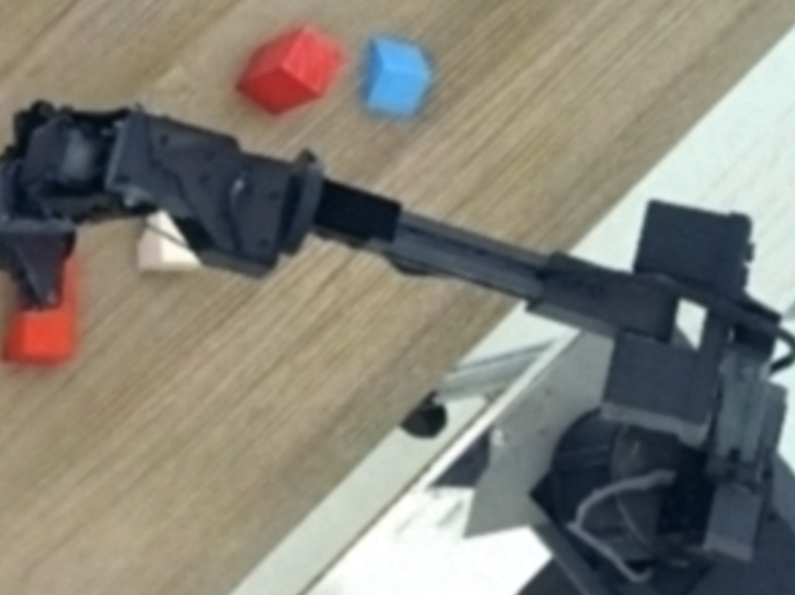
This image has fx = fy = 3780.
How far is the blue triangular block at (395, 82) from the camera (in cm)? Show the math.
Actual size ≈ 4.0 cm
Endpoints: (389, 113), (403, 43)
Apparent size = √((403 − 389)² + (113 − 43)²) = 71 px
Depth = focal length × actual size ÷ apparent size = 3780 × 4.0 ÷ 71 = 213.0 cm
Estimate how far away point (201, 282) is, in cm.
203.6
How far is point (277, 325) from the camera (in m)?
2.049
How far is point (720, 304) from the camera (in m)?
1.727
